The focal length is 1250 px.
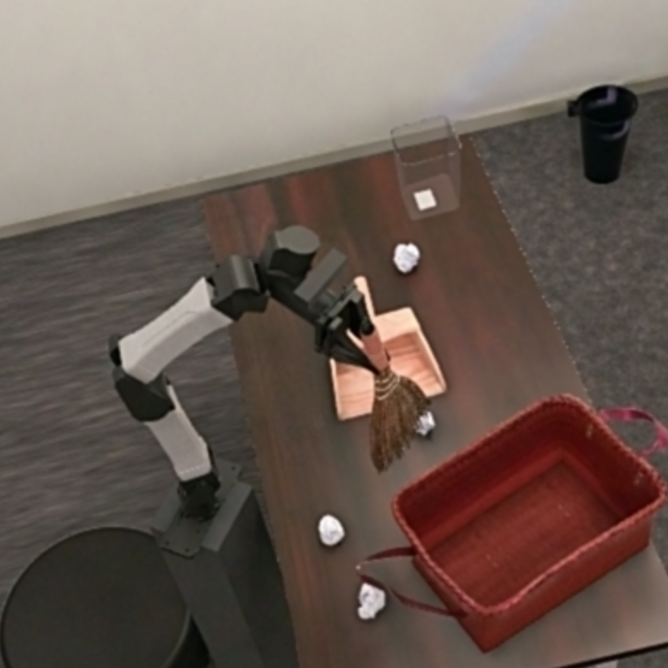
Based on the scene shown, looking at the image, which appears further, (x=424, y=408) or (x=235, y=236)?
(x=235, y=236)

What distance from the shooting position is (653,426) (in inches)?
120.18

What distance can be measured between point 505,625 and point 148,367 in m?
0.68

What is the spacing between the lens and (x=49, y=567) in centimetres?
276.4

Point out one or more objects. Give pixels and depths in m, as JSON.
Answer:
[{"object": "broom", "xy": [391, 396], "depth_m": 1.877}, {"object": "red storage basket", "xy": [570, 489], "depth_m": 2.148}, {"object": "clear plastic bin", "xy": [438, 152], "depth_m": 2.603}]

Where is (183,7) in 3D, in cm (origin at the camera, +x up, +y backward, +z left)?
(85.3, -324.7, 39.4)

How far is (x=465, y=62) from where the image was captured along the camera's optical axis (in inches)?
140.41

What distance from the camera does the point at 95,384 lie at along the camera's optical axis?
334.4 cm

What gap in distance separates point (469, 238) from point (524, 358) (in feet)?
1.06

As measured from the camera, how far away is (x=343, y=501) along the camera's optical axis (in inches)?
86.28

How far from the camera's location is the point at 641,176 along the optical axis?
3.56 meters

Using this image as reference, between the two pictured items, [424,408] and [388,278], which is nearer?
[424,408]

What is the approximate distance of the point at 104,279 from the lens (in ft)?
11.74

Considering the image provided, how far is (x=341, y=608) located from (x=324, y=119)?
1.90m

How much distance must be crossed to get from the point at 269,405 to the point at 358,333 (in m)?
0.55

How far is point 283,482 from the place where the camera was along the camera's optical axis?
87.82 inches

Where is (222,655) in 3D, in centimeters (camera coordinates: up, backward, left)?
(-67.3, -260.7, 23.3)

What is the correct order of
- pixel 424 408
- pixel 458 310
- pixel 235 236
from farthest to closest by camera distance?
pixel 235 236
pixel 458 310
pixel 424 408
